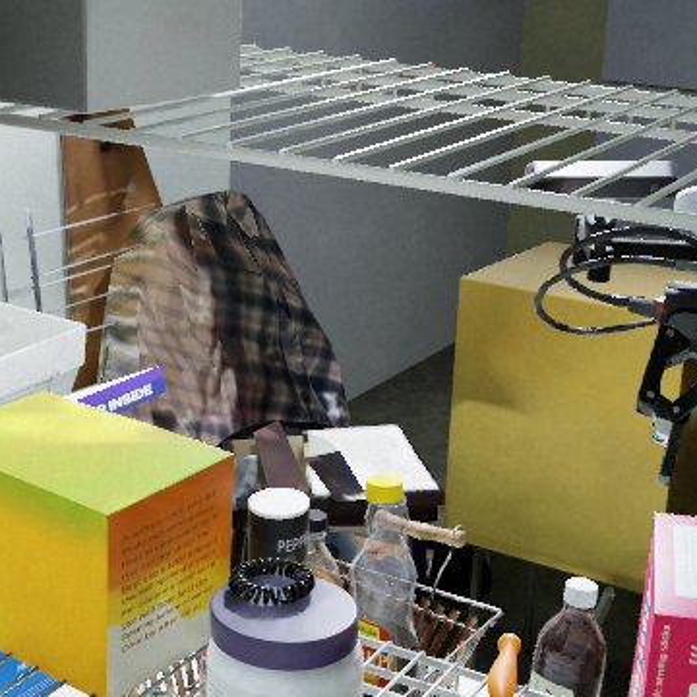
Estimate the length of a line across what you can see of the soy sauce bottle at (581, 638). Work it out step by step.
Real size ≈ 6.1 cm
Opposite edges: (540, 632), (605, 642)
Size in pixels = sqrt((605 - 540)^2 + (642 - 632)^2) = 66 px
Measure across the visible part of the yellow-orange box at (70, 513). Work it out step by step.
Real size ≈ 17.4 cm
Opposite edges: (23, 662), (104, 410)
Size in pixels = sqrt((104 - 23)^2 + (662 - 410)^2) = 265 px
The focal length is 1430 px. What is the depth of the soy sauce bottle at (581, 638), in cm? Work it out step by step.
Distance = focal length * real size / size in pixels = 1430 * 6.1 / 66 = 132.2 cm
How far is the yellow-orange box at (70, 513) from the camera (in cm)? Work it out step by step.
Distance = focal length * real size / size in pixels = 1430 * 17.4 / 265 = 93.9 cm
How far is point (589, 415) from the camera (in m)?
2.755
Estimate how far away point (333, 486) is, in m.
2.490
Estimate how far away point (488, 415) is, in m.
2.872
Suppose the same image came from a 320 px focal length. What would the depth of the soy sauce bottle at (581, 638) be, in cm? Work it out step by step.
Distance = focal length * real size / size in pixels = 320 * 6.1 / 66 = 29.6 cm
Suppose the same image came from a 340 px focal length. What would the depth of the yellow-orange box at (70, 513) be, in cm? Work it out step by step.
Distance = focal length * real size / size in pixels = 340 * 17.4 / 265 = 22.3 cm
